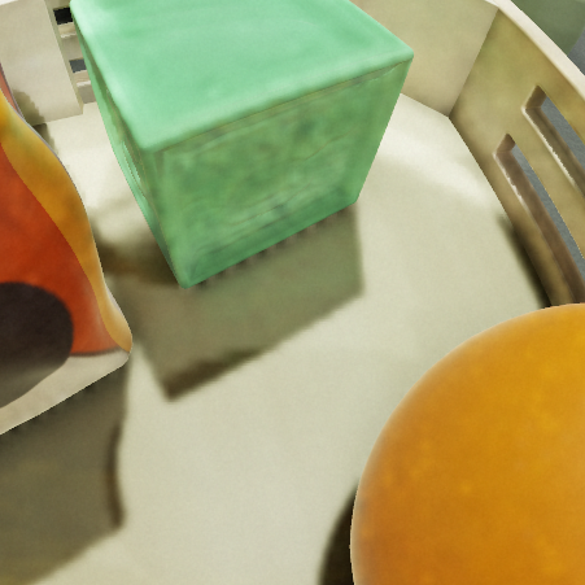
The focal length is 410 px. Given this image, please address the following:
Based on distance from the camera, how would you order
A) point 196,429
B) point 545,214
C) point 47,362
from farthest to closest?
point 545,214 > point 196,429 > point 47,362

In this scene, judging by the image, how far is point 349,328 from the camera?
100 mm

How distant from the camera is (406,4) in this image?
0.105 metres

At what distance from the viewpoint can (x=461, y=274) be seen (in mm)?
109

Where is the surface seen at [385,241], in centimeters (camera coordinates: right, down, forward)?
(2.6, -1.3, 11.1)

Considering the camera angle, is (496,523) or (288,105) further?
(288,105)

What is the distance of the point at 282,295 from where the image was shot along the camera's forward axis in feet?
0.335

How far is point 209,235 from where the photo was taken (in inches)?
3.44

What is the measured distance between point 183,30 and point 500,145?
0.100 metres

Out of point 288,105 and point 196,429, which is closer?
point 288,105

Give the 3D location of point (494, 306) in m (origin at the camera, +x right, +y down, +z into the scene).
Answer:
(0.056, 0.006, 0.106)

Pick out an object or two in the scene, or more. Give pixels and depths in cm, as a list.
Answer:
- green block (217, 139): 6.2 cm

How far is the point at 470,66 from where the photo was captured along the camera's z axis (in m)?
0.112

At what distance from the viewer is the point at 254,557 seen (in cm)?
7.8

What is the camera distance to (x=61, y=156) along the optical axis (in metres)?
0.111

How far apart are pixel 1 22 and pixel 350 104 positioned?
0.099 metres

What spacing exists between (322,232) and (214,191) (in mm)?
43

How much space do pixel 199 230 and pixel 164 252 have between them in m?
0.022
